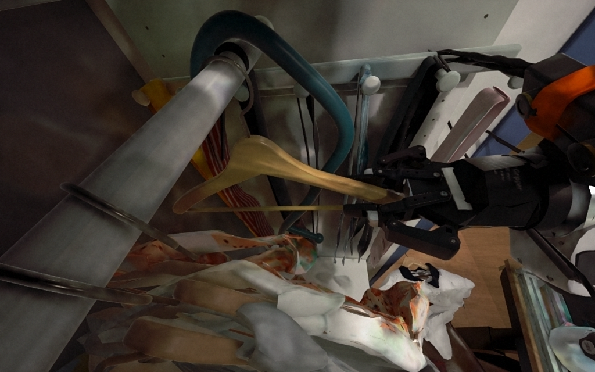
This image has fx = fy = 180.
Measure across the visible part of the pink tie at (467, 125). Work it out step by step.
Physical size ≈ 3.6 cm
Endpoints: (459, 118), (480, 136)
Size in pixels = √((480 - 459)² + (136 - 118)²) = 28 px
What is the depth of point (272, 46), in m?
0.154
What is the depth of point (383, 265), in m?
1.052
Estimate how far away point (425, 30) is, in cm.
21.4
